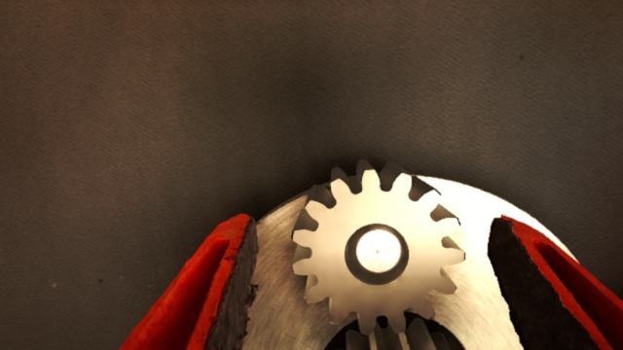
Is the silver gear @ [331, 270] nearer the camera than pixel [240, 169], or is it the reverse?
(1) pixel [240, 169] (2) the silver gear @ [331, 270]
2
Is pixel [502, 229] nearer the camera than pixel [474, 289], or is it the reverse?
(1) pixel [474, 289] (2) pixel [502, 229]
2
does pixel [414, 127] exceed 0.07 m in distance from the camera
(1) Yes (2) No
1
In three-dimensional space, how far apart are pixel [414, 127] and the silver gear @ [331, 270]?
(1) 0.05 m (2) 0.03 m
1
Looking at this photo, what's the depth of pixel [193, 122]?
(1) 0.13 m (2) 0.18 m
1
